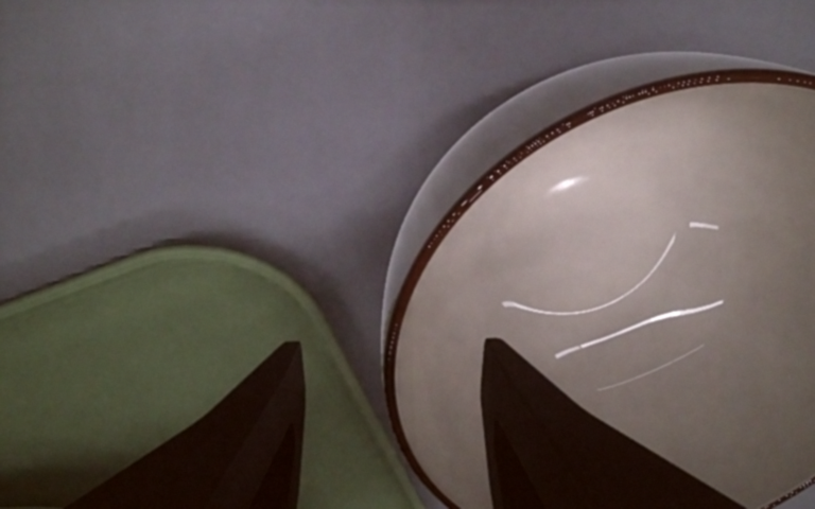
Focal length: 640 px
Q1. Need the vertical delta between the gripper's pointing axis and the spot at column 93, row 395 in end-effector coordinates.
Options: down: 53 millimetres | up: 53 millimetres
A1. down: 53 millimetres

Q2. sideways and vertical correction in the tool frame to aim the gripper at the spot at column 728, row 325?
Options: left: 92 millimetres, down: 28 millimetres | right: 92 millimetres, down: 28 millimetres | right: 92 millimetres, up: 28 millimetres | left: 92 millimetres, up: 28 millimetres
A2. right: 92 millimetres, down: 28 millimetres

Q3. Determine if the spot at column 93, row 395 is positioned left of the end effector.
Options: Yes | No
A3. Yes

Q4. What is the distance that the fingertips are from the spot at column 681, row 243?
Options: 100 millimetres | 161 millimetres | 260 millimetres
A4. 100 millimetres

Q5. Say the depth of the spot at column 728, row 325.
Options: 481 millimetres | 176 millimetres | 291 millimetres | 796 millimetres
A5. 176 millimetres

